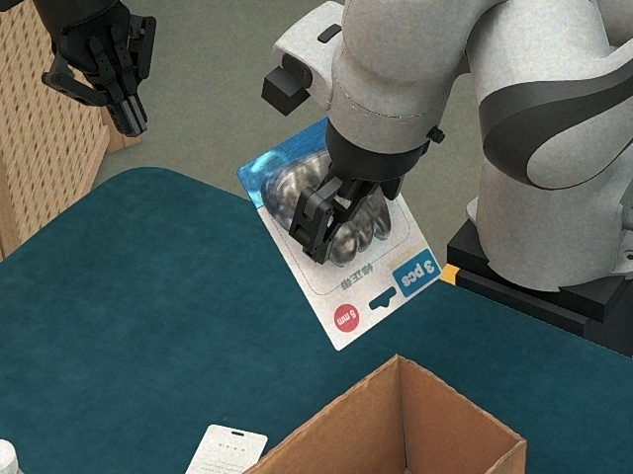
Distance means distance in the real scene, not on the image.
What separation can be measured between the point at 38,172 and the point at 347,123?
1485 mm

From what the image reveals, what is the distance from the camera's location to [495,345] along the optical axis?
1.70 metres

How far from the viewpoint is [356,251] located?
1.45 meters

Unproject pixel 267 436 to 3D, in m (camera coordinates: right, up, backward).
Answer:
(-0.044, -0.181, -1.626)

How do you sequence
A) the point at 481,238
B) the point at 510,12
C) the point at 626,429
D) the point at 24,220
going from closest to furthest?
the point at 510,12 < the point at 626,429 < the point at 481,238 < the point at 24,220

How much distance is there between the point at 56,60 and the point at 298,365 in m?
0.36

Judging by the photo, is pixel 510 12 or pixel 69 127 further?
pixel 69 127

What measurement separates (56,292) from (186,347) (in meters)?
0.15

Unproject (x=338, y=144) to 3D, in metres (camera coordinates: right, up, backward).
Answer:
(0.016, 0.068, -1.326)

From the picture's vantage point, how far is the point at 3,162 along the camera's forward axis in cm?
254.2

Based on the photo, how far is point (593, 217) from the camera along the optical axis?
1.68m

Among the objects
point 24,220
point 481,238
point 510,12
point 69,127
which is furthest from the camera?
point 69,127

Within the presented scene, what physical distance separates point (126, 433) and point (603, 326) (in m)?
0.49

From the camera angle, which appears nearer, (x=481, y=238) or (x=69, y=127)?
(x=481, y=238)

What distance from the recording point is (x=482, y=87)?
1212mm

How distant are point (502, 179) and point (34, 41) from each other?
1.14m

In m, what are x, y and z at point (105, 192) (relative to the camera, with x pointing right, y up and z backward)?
(-0.221, 0.047, -1.886)

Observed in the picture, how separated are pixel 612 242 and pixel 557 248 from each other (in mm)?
54

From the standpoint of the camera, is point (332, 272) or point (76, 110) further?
point (76, 110)

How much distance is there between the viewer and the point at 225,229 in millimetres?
1835

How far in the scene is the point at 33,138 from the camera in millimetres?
2669

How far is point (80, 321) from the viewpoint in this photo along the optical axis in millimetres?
1745

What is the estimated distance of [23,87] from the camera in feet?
8.54
